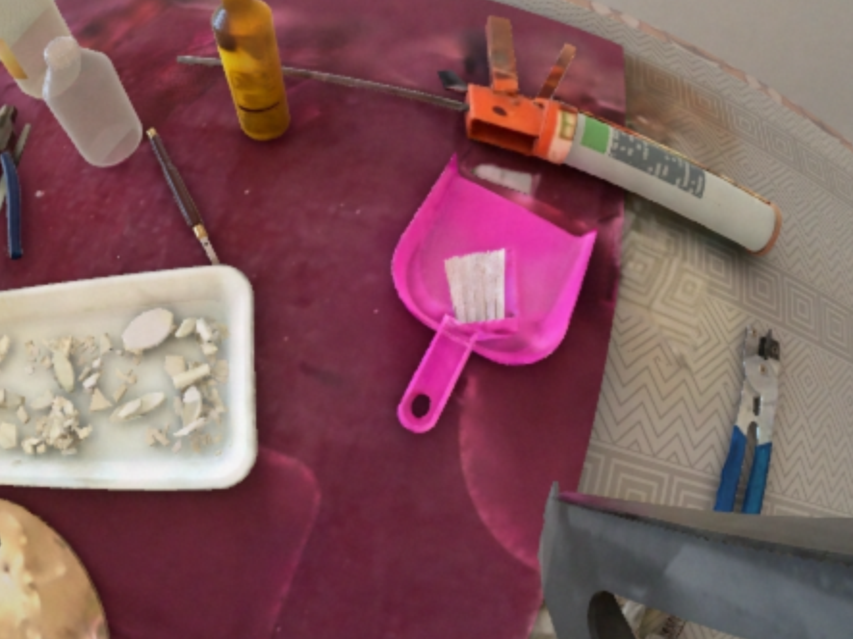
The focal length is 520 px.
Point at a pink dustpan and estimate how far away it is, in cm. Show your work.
Position in the image: (540, 276)
Opposite edges: (392, 270), (549, 353)
Size in pixels = sqrt((549 - 392)^2 + (353 - 270)^2) = 178 px
Actual size ≈ 12.3 cm
Distance = focal length * actual size / size in pixels = 520 * 12.3 / 178 = 35.9 cm
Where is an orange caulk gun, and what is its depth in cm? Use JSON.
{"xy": [495, 122], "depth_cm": 38.8}
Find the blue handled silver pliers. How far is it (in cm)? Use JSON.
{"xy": [757, 385], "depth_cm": 35.1}
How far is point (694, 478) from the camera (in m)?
0.338
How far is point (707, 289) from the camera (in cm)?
38.4
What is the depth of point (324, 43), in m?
0.452
